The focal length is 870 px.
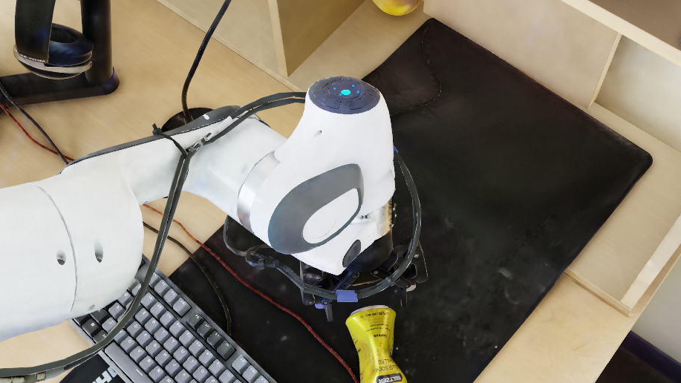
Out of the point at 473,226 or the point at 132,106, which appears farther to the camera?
the point at 132,106

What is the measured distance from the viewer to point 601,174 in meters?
1.221

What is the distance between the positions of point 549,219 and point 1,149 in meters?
0.813

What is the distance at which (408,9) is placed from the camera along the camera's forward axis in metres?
1.344

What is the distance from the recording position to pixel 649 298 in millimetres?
1152

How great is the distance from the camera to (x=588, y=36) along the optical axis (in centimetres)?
116.0

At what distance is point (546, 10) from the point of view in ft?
3.861

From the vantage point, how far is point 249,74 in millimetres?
1349

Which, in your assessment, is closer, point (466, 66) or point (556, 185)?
point (556, 185)

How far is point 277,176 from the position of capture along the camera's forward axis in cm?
79.9

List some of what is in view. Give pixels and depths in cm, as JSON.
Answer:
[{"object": "cable", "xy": [20, 108], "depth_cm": 130.4}, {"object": "black headphones", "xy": [36, 15], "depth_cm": 106.4}, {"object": "drink can", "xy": [385, 372], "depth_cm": 104.2}]

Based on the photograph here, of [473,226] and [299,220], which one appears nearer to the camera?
[299,220]

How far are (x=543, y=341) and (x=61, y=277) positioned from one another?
70.7 cm

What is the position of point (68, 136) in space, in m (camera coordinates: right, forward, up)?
(-0.411, 1.309, 0.084)

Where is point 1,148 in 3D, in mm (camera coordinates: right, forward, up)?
(-512, 1304, 66)

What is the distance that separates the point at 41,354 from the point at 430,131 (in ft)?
2.032

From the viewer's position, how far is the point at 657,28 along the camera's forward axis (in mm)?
757

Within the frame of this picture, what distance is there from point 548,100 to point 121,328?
2.702 ft
